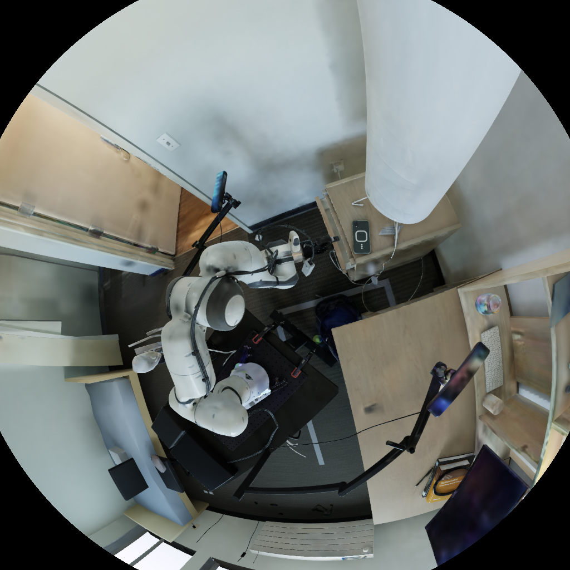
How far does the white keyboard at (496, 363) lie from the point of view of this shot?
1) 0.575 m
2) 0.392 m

1)

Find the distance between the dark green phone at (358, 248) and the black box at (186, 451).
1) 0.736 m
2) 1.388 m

2)

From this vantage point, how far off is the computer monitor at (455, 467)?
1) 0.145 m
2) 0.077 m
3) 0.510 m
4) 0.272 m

3)

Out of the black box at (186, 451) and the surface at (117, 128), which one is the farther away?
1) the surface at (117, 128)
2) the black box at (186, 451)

2)

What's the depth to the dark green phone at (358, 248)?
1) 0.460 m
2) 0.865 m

2)

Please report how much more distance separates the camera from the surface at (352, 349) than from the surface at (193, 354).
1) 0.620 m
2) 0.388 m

2)

